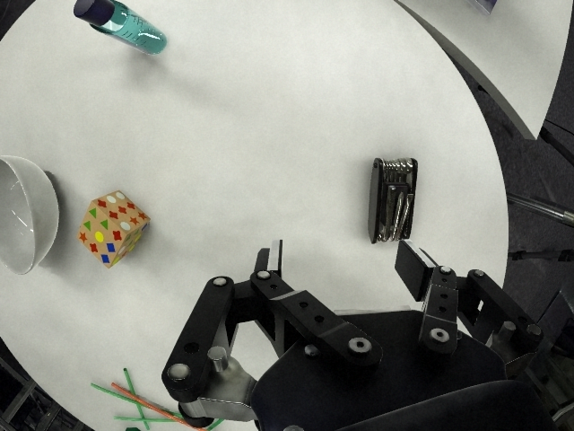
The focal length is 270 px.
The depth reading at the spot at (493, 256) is 29.1 cm.
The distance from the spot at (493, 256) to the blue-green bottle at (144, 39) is 48.6 cm.
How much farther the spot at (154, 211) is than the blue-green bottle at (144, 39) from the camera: 9.3 cm.
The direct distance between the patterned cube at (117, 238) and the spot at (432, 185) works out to 33.7 cm.
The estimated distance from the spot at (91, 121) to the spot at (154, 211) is 13.8 cm.
